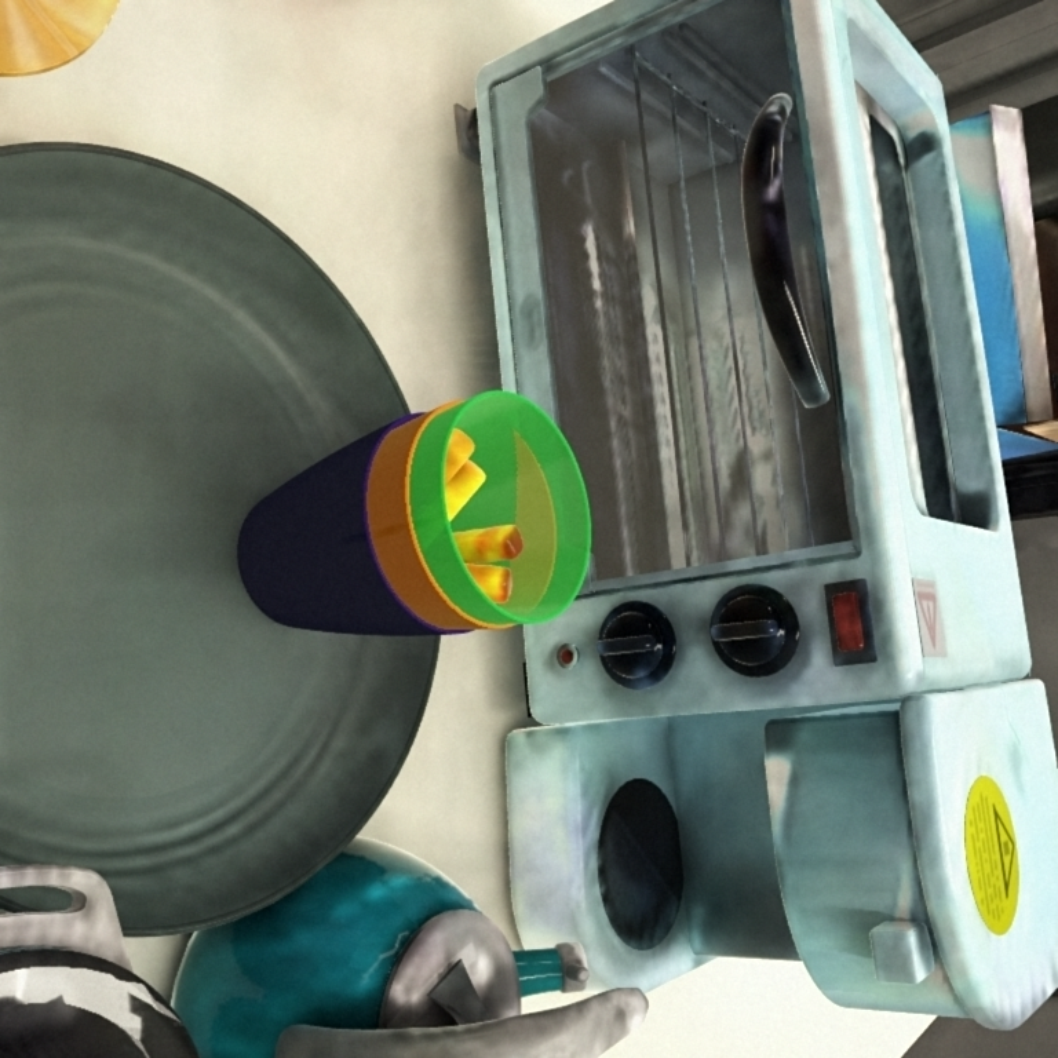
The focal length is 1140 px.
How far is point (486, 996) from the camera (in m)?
0.381
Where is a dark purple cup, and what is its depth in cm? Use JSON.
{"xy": [314, 520], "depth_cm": 37.9}
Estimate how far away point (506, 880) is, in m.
0.526
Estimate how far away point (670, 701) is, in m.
0.473
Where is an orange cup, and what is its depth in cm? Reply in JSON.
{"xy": [385, 511], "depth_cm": 35.8}
